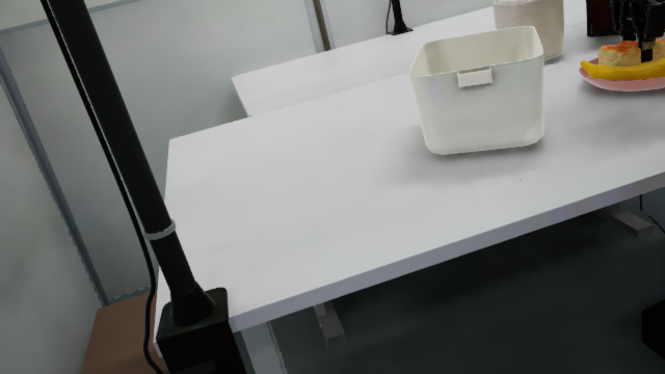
Prompt: If you stretched a string from the white box near [447, 83] straight to the pink plate near [661, 80], how long would it be? Give it in millimetres.
Response: Straight line: 374 mm.

Prompt: If you stretched a string from pixel [120, 356] straight to pixel [473, 175], how long would it be? Give it in millimetres.
Response: Straight line: 1151 mm.

Prompt: If you stretched a string from pixel [662, 171] straight to pixel [572, 145], how long would it be? Give it in millimetres.
Response: Straight line: 141 mm.

Prompt: If you stretched a string from pixel [645, 158] straight to pixel [51, 325], how long would it be? Give it in millimetres.
Response: Straight line: 1491 mm.

